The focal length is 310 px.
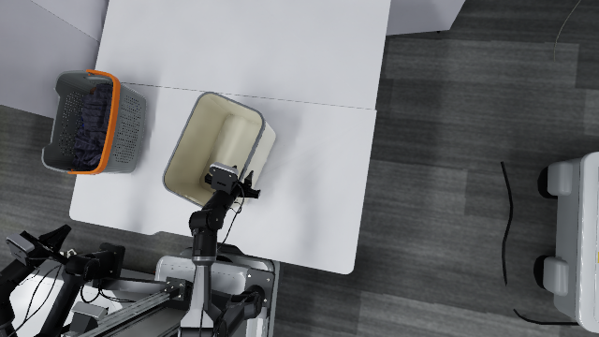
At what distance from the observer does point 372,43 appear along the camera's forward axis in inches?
45.67

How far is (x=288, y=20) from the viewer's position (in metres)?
1.228

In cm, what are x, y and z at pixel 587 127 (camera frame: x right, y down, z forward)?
(152.5, -21.6, 166.9)

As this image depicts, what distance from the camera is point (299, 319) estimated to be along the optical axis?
72.54 inches

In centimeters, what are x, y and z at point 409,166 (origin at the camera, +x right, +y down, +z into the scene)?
(63.3, -1.3, 181.2)

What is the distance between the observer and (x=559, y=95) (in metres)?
1.708

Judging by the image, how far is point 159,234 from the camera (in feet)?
6.729

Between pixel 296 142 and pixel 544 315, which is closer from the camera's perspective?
pixel 296 142

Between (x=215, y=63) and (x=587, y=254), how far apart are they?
1711 mm

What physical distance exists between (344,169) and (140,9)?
1.112 meters

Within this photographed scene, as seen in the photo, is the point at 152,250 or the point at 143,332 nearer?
the point at 143,332

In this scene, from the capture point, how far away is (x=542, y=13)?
1.761 meters

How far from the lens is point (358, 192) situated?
1.119 metres

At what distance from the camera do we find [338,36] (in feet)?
3.893

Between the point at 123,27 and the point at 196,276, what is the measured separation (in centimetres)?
119.0

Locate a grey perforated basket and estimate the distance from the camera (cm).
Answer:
(75, 81), 121.5 cm

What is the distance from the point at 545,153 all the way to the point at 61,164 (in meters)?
2.281

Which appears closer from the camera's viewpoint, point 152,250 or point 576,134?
point 576,134
